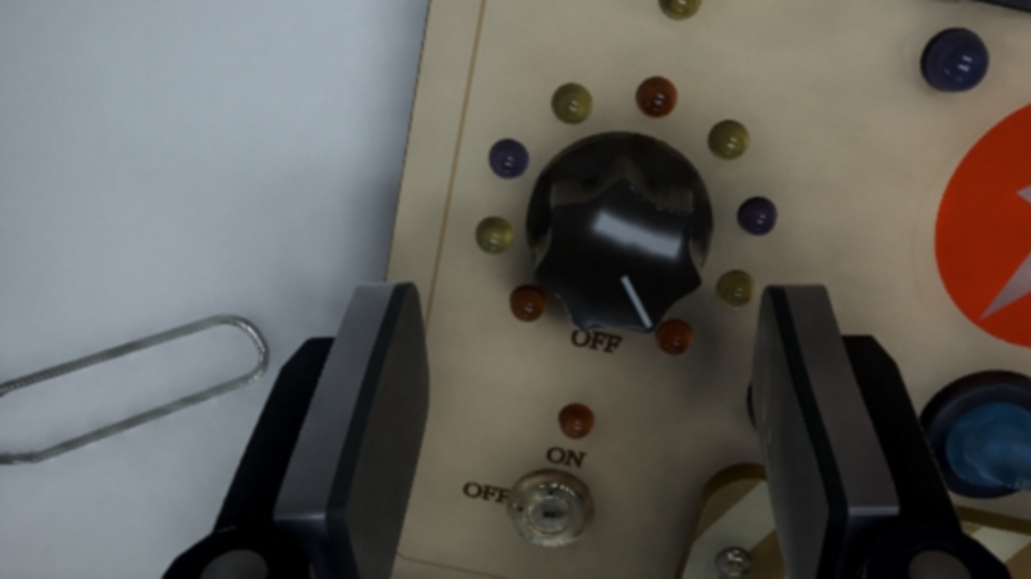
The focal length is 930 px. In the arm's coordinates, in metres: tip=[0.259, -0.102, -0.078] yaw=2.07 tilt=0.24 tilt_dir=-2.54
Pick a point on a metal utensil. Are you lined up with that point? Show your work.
Metal utensil: pixel (30, 458)
Going straight down, the gripper lands at: (595, 313)
Offset right in the picture ≈ -0.113 m
Offset up in the picture ≈ -0.053 m
Picture right, in the arm's axes = (cos(yaw), sin(yaw)) = (cos(2.07), sin(2.07)) = (-0.479, 0.878)
Picture up, in the arm's axes = (-sin(yaw), cos(yaw)) = (-0.878, -0.479)
Move = offset right × picture right + offset up × picture up = -0.113 × (-0.479, 0.878) + (-0.053) × (-0.878, -0.479) = (0.101, -0.074) m
New position = tip + move = (0.259, -0.102) + (0.101, -0.074) = (0.360, -0.176) m
Distance to move = √(0.101² + (-0.074)²) = 0.125 m
Lined up (within 0.02 m)? 0.125 ≥ 0.02, so no
